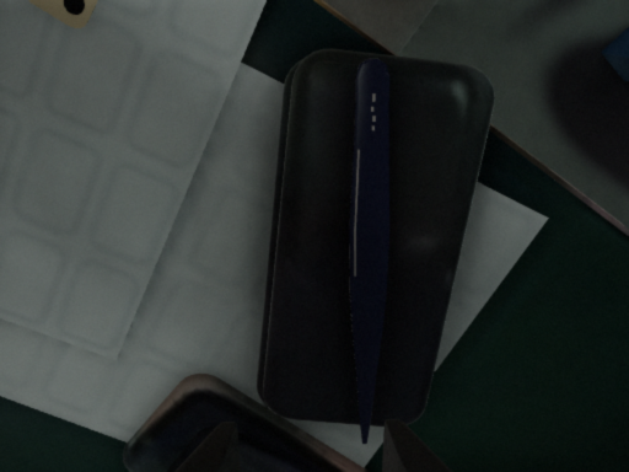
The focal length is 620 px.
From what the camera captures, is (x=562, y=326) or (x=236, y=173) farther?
(x=562, y=326)

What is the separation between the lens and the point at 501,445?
23.7 cm

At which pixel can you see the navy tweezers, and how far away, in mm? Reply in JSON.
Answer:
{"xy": [374, 234], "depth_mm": 173}

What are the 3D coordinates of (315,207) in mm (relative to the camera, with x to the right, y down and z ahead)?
(0, -8, 175)

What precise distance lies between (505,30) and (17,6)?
86.2 centimetres

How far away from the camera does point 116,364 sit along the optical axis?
217 mm

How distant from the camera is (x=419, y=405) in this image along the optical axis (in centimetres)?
20.4

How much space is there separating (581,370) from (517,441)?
3.8 cm

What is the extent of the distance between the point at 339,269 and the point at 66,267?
0.089m

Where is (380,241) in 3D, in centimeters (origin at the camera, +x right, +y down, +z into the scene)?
(1.8, 0.2, 17.4)

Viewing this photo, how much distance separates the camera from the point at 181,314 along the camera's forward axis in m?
0.210

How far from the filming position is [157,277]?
0.204 meters

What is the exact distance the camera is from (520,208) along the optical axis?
0.196 m

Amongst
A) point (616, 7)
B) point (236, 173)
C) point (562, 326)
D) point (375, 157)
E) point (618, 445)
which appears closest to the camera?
point (375, 157)

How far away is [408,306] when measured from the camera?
0.618ft

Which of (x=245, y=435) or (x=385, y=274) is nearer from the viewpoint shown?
(x=385, y=274)

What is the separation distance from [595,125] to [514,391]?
861 mm

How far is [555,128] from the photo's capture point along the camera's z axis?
97.3 cm
